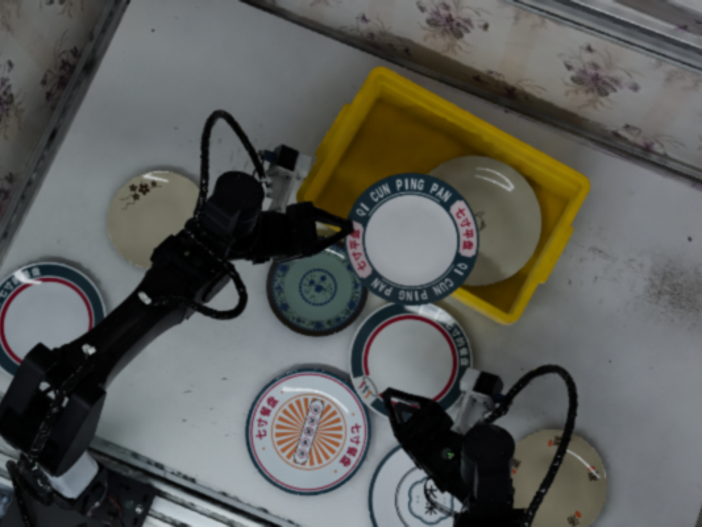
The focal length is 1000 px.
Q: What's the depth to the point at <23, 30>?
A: Maybe 1.45 metres.
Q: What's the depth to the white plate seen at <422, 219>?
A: Maybe 1.37 metres.
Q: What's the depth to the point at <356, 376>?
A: Maybe 1.47 metres.
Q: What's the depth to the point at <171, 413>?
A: Maybe 1.49 metres.
